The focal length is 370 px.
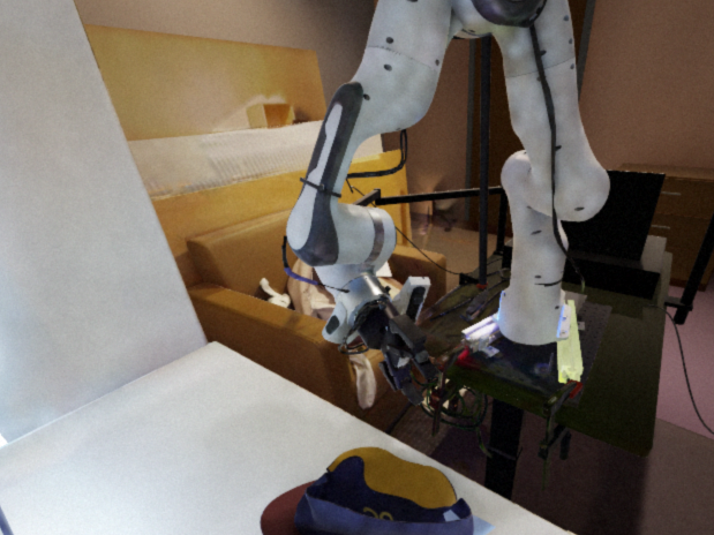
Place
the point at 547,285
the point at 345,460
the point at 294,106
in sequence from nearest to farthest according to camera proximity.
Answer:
1. the point at 345,460
2. the point at 547,285
3. the point at 294,106

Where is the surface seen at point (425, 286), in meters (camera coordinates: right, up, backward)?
(0.129, -0.038, -0.622)

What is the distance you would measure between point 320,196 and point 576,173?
15.93 inches

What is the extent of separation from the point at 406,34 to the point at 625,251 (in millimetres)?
934

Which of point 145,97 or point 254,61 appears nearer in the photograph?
point 145,97

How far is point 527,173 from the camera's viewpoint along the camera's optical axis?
656mm

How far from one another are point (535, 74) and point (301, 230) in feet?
1.40

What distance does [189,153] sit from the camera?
1.68 meters

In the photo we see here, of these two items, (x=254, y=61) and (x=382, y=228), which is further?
(x=254, y=61)

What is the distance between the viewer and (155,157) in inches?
62.68

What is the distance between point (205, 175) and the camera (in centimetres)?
173.6

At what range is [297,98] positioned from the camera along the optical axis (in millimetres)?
2124

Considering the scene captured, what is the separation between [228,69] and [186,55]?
0.578 feet

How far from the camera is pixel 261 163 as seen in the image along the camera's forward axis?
1.93 meters

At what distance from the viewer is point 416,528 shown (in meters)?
0.31

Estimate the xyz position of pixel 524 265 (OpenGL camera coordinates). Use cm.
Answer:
(35.3, 0.0, -69.9)

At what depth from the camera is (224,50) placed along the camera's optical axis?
182.8 cm
